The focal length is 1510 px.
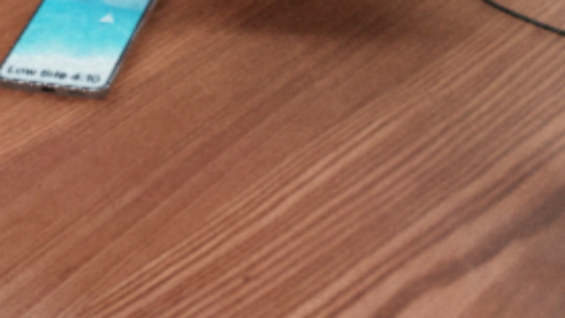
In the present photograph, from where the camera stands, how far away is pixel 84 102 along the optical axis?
36.35 inches

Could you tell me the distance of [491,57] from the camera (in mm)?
982

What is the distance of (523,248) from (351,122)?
14.6cm

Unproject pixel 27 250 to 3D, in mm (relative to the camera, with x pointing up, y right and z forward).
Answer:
(-48, -134, 813)

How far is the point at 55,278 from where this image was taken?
796 millimetres

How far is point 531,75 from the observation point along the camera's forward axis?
966 millimetres

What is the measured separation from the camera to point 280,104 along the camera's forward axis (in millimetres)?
929

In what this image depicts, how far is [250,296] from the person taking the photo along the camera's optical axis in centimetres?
78.9

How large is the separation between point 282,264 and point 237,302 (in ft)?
0.126

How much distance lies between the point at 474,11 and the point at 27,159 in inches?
13.06

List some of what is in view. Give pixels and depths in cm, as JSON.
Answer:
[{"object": "phone", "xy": [88, 21], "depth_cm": 98.0}]

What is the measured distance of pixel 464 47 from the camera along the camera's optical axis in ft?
3.248

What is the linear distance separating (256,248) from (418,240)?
8.9 cm

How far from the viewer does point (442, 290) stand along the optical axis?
0.797 metres

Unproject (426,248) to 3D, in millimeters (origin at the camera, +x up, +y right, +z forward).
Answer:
(-49, 79, 825)
